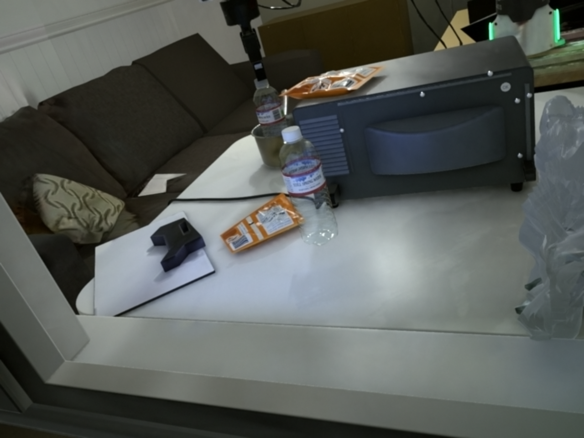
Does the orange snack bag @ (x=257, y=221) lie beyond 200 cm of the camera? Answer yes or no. No
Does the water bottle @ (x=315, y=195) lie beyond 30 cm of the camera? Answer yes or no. Yes
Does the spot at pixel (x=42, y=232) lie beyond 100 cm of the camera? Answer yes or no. Yes
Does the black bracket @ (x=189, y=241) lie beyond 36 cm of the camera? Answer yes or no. Yes
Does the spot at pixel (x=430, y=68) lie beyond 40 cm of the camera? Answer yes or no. Yes
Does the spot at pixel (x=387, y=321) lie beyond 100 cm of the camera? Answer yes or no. No
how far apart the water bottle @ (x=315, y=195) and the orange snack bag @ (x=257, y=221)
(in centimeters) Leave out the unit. 17.0
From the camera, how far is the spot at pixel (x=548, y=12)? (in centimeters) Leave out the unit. 116.2
